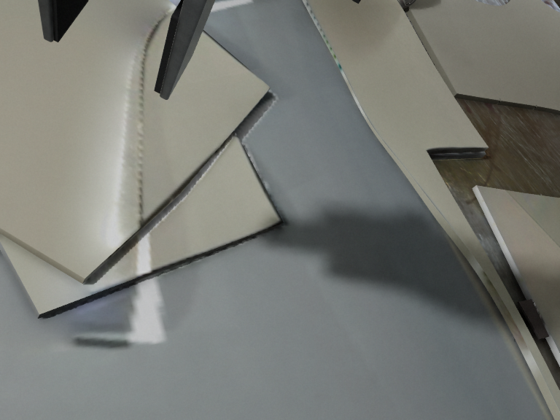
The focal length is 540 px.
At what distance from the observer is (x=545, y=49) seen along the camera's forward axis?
1159 mm

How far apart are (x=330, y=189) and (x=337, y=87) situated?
181mm

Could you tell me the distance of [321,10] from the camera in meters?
0.774

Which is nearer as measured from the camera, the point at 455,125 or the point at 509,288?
the point at 509,288

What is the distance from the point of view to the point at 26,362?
35.0 centimetres

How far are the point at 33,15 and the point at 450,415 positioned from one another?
0.522 m

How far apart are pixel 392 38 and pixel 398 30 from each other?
0.031 m

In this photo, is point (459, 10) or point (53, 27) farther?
point (459, 10)

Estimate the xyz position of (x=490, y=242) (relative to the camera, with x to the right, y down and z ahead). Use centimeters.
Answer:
(26.8, 4.1, 69.4)

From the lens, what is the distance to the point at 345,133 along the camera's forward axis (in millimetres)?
654

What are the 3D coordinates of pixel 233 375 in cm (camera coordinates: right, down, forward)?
(-3.5, 12.6, 41.2)

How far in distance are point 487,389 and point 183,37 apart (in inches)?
18.32

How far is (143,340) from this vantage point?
39.4 cm

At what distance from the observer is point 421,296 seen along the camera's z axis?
1.830 feet

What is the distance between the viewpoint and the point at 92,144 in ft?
1.473

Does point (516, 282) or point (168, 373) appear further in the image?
point (516, 282)

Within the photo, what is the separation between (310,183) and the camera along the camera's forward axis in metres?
0.574

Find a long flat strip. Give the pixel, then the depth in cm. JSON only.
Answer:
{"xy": [526, 305], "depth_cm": 64.1}
